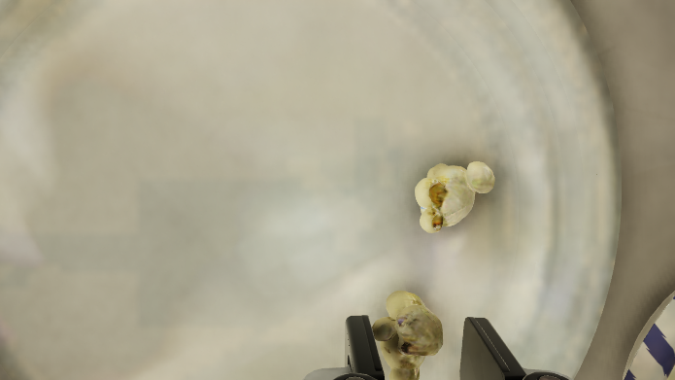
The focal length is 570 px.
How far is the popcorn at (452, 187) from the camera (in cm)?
16.8
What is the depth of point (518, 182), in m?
0.183
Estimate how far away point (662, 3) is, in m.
0.182
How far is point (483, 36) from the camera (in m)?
0.163
